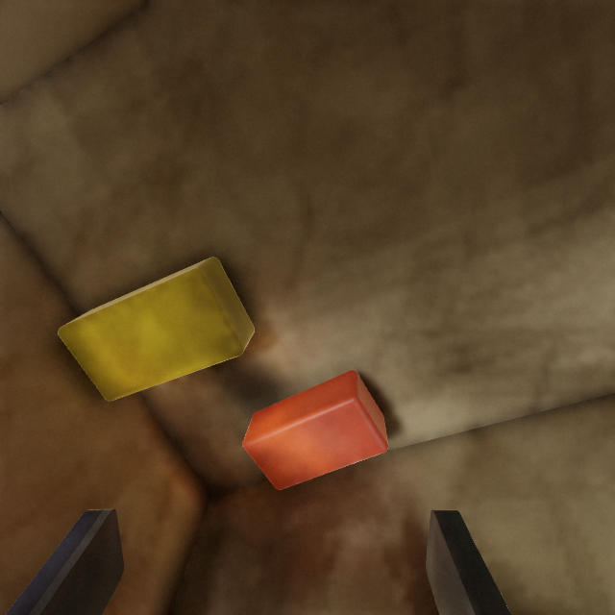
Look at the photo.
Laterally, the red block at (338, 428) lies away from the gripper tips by 2.2 centimetres to the right.
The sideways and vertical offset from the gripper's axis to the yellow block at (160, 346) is 4.5 centimetres to the left and 3.8 centimetres up.
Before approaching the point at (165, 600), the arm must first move 4.7 centimetres to the left and 6.3 centimetres down.
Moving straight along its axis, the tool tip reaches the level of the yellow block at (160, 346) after 3.3 centimetres.
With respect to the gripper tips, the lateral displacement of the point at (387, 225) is 3.9 centimetres to the right.
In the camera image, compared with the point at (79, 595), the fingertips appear higher.
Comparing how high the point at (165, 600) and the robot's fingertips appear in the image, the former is lower.
